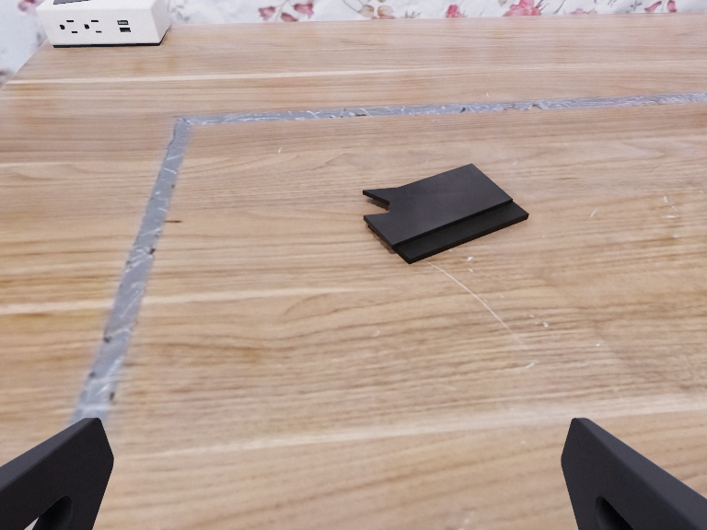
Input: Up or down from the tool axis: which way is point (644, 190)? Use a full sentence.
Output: To aim directly at point (644, 190), the end effector must shift, in its own frame, down.
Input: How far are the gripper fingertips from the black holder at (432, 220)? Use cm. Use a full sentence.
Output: The gap between the jaw tips and the black holder at (432, 220) is about 28.5 centimeters.
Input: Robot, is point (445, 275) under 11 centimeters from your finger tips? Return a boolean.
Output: False
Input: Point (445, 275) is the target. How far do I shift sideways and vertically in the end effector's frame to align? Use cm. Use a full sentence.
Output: To center point (445, 275) on the tool axis, the gripper moves 6.7 centimeters right and 8.8 centimeters down.
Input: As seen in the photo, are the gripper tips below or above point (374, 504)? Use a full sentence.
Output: The gripper tips appear above point (374, 504) in the photo.
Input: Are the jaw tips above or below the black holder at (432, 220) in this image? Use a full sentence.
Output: In the image, the jaw tips are below the black holder at (432, 220).
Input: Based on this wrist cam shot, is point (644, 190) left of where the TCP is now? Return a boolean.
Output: False
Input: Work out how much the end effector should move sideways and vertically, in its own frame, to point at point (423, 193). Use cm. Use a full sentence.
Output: The alignment correction needed for point (423, 193) in the gripper's frame is 5.7 centimeters right and 5.0 centimeters down.
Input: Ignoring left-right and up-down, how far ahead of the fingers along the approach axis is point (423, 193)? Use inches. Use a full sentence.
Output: Counting only the direction the gripper points, point (423, 193) is ahead of the jaw tips by 11.9 inches.
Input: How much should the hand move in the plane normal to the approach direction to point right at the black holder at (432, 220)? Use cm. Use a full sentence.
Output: Aligning the claw with the black holder at (432, 220) in the gripper's frame takes 6.1 centimeters right and 6.1 centimeters down.
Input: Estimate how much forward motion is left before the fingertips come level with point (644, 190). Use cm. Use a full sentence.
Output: The gripper's remaining advance to be level with point (644, 190) is 33.2 centimeters.
